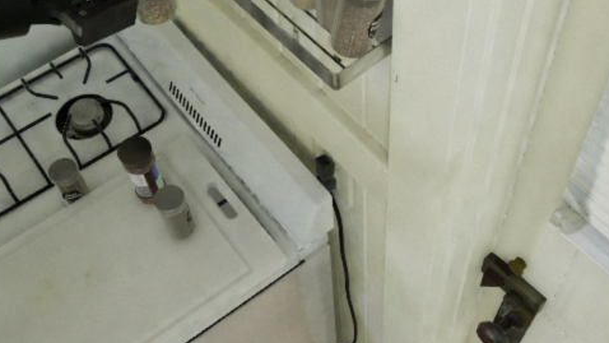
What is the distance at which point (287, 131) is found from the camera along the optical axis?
1.227m

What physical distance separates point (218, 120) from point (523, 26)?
0.668 metres

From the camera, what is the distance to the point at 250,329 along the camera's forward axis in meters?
1.265

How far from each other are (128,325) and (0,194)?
38.2 cm

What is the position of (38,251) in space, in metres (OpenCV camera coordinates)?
(-0.400, 0.121, 1.177)

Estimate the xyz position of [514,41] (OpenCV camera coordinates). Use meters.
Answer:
(0.185, -0.115, 0.687)

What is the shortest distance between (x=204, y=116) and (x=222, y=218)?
0.193 metres

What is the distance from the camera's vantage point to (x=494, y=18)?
63.8 centimetres

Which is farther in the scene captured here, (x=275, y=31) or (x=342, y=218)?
(x=342, y=218)

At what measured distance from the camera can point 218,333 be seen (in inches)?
47.08

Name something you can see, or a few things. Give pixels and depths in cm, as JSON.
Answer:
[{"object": "burner grate", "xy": [80, 54], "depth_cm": 143.2}, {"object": "grey spice shaker", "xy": [75, 194], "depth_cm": 121.9}, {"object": "black capped bottle", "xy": [140, 180], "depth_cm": 115.4}, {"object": "spice jar", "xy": [166, 204], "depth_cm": 110.1}]

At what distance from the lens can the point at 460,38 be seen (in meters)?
0.644

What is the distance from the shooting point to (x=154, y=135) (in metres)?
1.333

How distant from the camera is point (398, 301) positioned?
1206 mm

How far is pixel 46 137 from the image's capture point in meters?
1.375

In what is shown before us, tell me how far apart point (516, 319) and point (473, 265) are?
0.528ft

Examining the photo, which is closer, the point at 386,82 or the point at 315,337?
the point at 386,82

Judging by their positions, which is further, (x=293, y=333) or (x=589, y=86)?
(x=293, y=333)
